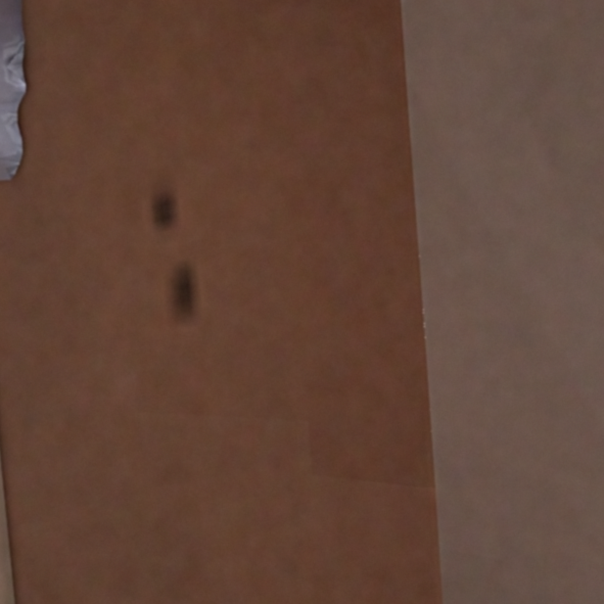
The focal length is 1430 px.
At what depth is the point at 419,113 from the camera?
48.0cm

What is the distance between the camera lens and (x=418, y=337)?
48.8 centimetres

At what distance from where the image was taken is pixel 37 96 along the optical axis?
733 millimetres

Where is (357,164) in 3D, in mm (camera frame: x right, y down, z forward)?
(20, -49, 510)

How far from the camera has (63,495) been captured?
74.9 centimetres

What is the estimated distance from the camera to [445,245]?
1.546 feet

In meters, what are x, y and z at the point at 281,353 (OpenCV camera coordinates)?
(-0.008, 0.020, 0.559)

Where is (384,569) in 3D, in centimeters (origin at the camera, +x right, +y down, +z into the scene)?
(3.0, 9.6, 51.2)

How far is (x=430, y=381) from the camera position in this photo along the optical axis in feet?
1.590

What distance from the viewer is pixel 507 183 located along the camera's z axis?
440 mm

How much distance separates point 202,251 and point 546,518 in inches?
8.82

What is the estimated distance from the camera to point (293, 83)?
1.770 feet

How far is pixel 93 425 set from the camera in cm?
70.6

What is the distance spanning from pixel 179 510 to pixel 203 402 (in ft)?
0.189
